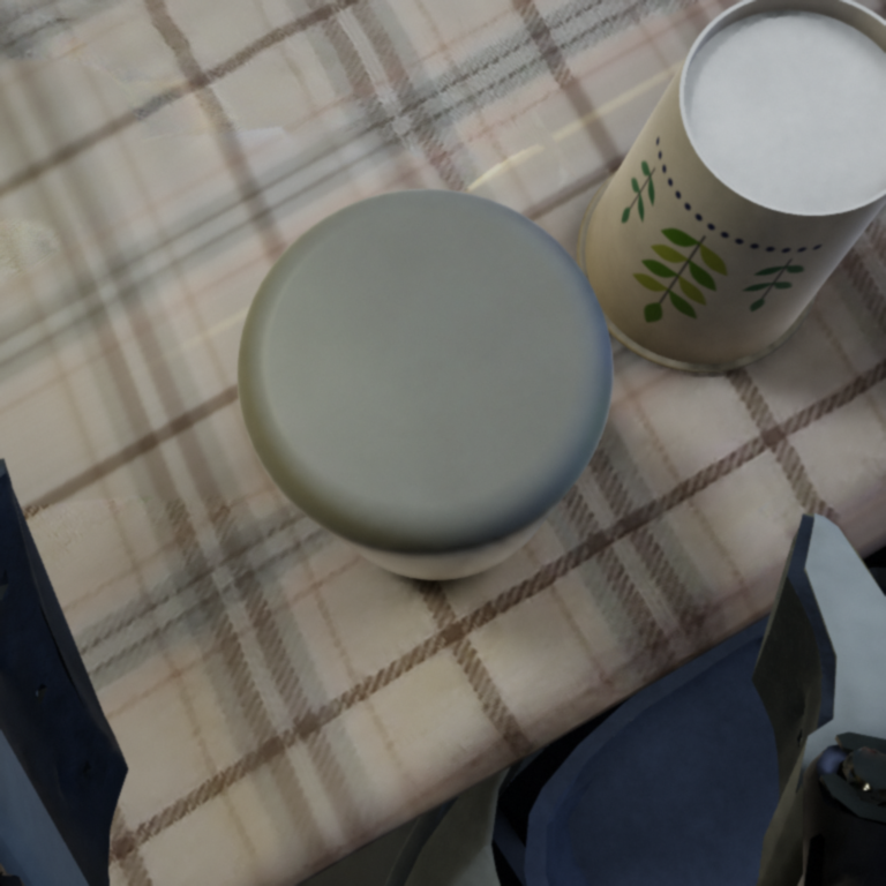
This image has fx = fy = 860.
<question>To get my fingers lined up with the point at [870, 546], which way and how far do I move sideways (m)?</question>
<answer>right by 0.124 metres</answer>
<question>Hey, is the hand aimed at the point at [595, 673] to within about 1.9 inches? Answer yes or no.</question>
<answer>no</answer>
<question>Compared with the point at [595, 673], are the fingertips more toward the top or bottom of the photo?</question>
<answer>top</answer>
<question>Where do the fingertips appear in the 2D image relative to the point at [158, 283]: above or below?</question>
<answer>below</answer>
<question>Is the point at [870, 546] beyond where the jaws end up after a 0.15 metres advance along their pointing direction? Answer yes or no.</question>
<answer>no</answer>
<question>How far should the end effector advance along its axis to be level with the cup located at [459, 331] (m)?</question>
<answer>around 0.035 metres</answer>
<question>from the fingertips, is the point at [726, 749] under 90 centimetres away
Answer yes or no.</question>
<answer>yes</answer>
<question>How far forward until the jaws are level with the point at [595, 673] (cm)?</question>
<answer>around 5.0 centimetres</answer>
